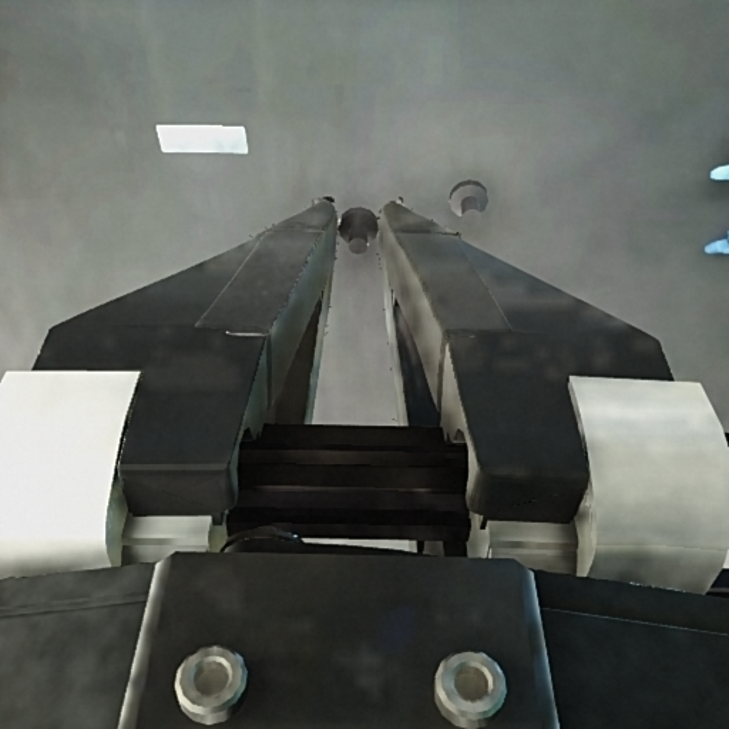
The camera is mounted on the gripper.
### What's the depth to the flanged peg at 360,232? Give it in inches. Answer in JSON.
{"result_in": 6.1}

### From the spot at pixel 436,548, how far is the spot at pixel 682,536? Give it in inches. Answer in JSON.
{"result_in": 1.4}

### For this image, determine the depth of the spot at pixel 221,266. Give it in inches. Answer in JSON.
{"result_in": 4.4}

